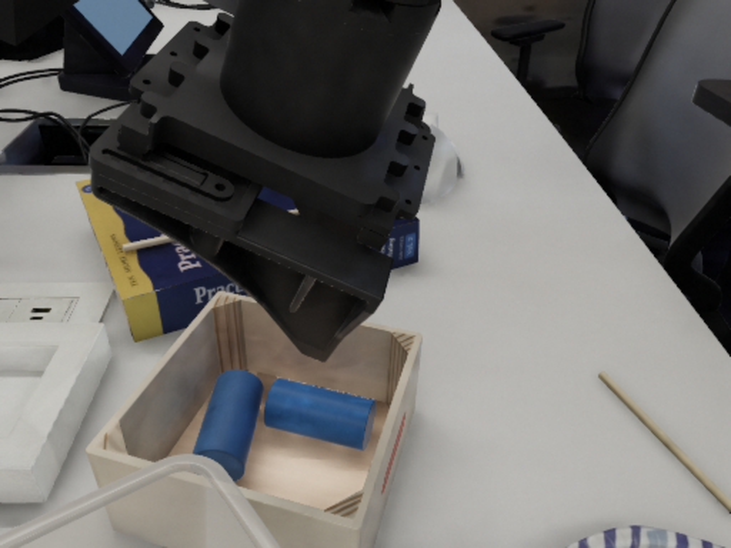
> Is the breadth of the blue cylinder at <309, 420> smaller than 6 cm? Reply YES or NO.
YES
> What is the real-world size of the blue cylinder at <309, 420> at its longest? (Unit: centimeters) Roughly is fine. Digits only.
6
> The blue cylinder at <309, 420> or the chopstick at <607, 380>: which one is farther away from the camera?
chopstick
